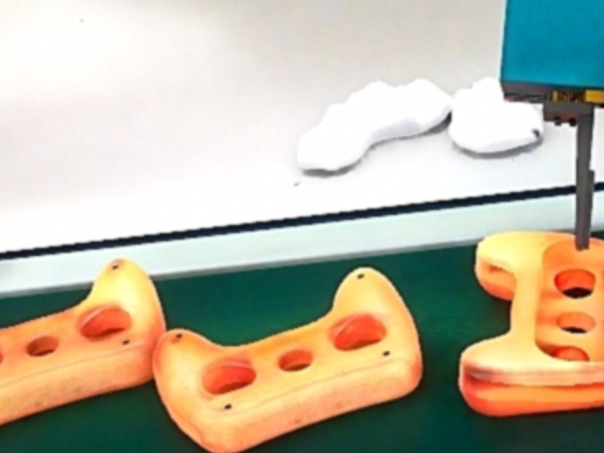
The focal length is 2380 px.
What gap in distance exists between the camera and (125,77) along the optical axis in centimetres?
163.2

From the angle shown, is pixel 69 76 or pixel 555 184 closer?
pixel 555 184

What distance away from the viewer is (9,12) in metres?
1.758

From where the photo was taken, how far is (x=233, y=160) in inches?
59.26

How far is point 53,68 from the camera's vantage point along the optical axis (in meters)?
1.665

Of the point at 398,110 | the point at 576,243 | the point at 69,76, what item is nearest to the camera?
the point at 576,243

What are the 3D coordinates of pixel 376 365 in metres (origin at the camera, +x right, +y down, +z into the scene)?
(0.039, 0.073, 1.241)

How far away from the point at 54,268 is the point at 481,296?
0.270 meters

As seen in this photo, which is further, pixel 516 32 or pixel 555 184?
pixel 555 184

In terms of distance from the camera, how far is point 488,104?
4.829 ft

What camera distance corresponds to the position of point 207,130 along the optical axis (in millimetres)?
1545

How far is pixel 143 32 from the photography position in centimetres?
168.8

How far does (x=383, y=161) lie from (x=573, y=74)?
235 mm

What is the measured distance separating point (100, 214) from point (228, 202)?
0.269ft

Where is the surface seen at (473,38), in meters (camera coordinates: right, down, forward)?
(0.115, -0.126, 1.588)

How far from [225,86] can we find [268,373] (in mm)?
385

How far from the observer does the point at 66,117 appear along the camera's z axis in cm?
159.7
